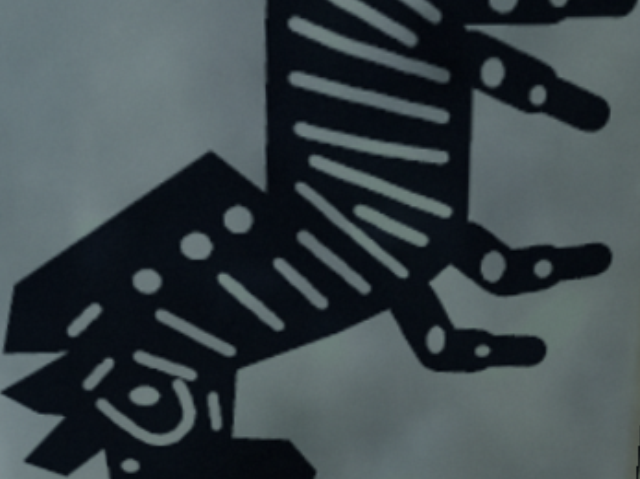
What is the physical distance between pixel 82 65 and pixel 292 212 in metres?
0.024

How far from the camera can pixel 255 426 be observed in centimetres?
11.0

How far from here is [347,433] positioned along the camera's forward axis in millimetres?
112

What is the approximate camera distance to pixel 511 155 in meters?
0.101

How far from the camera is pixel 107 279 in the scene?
4.03 inches

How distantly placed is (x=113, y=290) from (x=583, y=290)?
1.89 inches

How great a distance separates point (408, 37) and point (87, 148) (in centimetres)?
3.1

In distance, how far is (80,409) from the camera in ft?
0.355

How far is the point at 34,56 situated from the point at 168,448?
0.044m

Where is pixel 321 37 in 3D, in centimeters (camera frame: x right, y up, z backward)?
(0.0, 1.8, -9.4)

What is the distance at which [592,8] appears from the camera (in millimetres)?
96

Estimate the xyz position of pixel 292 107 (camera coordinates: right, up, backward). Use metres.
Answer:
(-0.003, 0.012, -0.097)

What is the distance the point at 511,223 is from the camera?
104mm

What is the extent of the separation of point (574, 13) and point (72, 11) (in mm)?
45

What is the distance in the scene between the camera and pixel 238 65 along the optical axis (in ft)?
0.311

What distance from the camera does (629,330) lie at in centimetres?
11.2

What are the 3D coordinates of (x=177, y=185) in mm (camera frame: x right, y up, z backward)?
(-14, 5, -99)

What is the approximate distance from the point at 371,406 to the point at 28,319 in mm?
37
